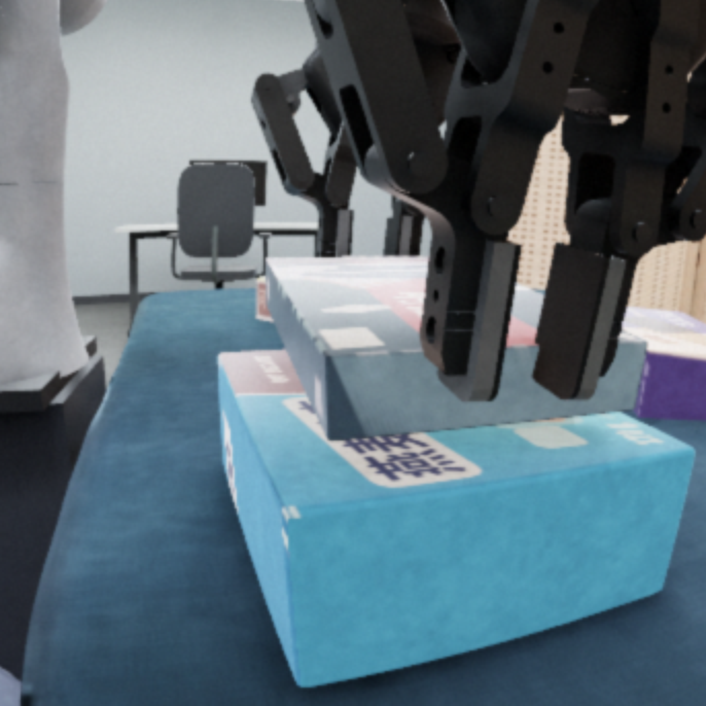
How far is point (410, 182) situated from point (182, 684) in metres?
0.142

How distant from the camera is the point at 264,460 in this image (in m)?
0.163

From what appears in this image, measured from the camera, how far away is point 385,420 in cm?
15.4

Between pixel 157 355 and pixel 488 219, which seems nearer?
pixel 488 219

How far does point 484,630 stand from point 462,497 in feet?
0.158

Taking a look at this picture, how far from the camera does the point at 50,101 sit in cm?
38.6

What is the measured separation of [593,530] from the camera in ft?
0.535

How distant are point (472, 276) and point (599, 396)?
0.067 metres

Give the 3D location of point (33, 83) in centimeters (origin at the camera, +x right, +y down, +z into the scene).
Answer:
(-23.3, -18.8, 36.7)

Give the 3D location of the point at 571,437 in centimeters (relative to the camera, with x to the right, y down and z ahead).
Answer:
(6.7, 2.6, 17.9)

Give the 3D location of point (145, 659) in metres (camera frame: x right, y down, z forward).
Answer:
(-0.065, 0.088, 0.158)

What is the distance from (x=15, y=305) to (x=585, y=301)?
0.389 m

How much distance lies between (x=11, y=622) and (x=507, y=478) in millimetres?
462

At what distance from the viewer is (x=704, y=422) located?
36.1cm

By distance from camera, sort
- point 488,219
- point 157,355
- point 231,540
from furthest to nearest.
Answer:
point 157,355 → point 231,540 → point 488,219

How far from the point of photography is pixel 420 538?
0.479 ft

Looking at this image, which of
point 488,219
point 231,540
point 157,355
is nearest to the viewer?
point 488,219

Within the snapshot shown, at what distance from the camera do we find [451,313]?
0.130 m

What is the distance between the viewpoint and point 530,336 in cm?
16.4

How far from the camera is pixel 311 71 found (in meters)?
0.271

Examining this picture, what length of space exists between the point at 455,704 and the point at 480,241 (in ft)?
0.388
